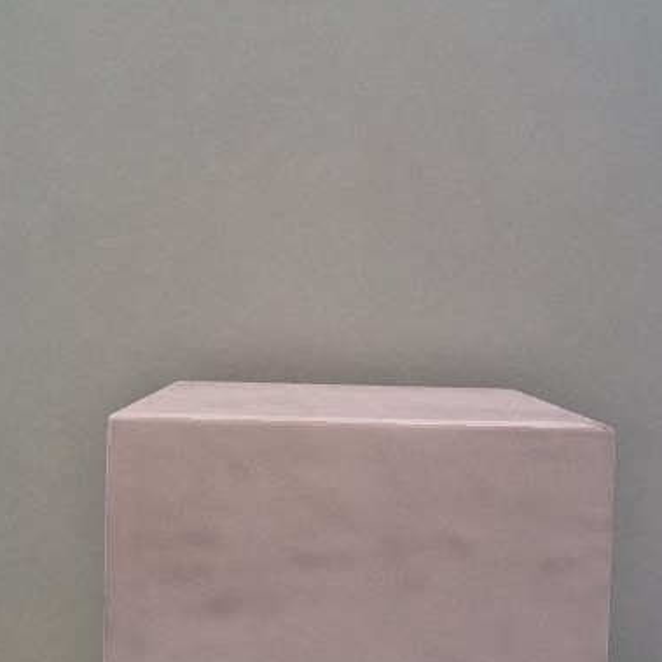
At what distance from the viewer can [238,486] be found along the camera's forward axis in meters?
0.118

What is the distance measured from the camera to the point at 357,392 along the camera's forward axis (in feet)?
0.529

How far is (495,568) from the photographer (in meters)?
0.119

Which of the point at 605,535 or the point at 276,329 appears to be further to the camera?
the point at 276,329

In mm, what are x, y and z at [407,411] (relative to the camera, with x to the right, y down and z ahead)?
(10, 10, 131)

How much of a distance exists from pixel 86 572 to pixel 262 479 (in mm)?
74

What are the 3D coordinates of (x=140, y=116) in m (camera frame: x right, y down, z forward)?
(-0.033, -0.038, 0.177)

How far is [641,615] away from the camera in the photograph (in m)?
0.180

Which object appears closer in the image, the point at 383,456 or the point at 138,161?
the point at 383,456

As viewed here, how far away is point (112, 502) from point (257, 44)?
9.3 centimetres

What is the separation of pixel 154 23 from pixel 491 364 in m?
0.084

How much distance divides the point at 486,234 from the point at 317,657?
86 millimetres

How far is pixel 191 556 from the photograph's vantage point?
118 millimetres

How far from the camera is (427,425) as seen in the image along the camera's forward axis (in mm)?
119

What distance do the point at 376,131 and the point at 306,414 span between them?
72 mm

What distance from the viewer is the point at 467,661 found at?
119 millimetres

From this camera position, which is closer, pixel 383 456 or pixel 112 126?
pixel 383 456

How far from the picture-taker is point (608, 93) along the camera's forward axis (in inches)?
7.03

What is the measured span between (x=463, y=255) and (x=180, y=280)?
1.96 inches

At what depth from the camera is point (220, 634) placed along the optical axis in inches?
4.66

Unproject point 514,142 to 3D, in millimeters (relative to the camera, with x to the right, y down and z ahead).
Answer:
(32, -33, 178)
